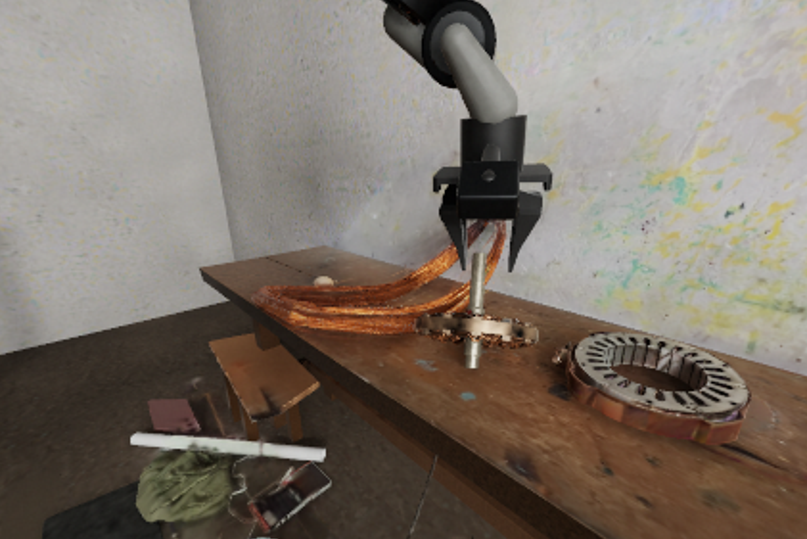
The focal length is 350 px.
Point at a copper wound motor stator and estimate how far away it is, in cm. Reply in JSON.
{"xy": [466, 323], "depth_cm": 33.3}
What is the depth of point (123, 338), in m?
1.605
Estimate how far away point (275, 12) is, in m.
1.107
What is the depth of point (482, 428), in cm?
30.2
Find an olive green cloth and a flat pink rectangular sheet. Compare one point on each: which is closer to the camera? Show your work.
Olive green cloth: at (163, 482), depth ≈ 80.7 cm
Flat pink rectangular sheet: at (177, 411), depth ≈ 108.6 cm
Compare the depths: 80.7 < 108.6
Closer: olive green cloth
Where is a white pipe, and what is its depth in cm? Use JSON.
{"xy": [194, 444], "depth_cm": 93.3}
